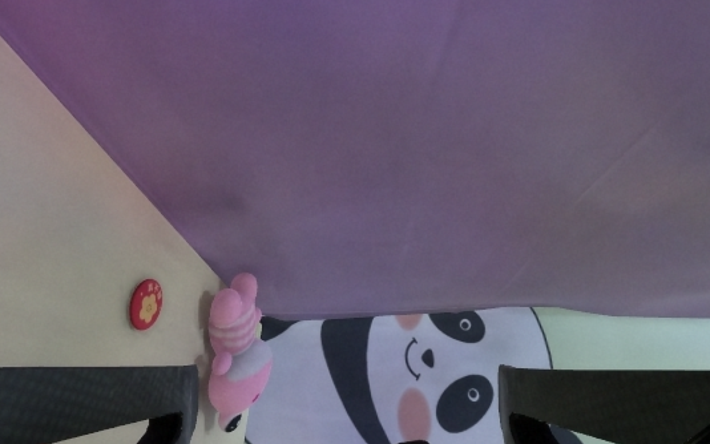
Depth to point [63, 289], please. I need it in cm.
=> About 25 centimeters
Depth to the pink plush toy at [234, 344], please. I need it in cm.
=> About 50 centimeters
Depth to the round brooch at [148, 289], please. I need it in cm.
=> About 35 centimeters
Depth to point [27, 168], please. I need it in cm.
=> About 22 centimeters
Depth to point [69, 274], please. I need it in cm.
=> About 26 centimeters
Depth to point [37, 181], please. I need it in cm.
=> About 23 centimeters
